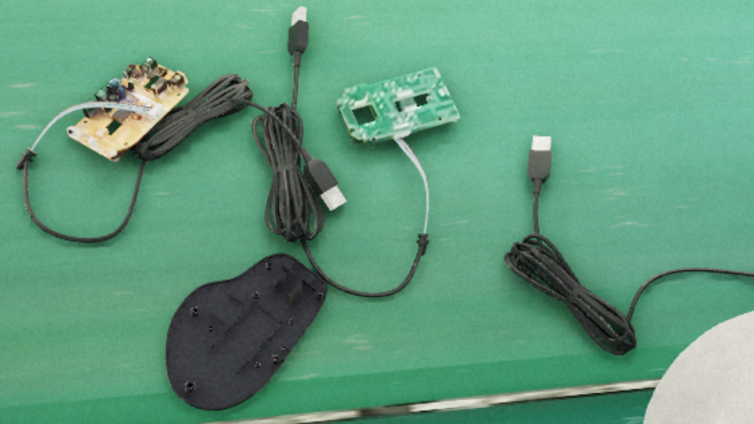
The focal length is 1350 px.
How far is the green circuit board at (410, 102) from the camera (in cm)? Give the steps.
True size ≈ 7.6 cm
Edge pixels: (345, 120), (449, 92)
Size in the image = sqrt((449 - 345)^2 + (120 - 92)^2) = 108 px
Distance = focal length * true size / size in the image = 1350 * 7.6 / 108 = 95.0 cm
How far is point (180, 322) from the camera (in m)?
0.824
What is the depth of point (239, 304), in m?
0.837
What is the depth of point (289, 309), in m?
0.843
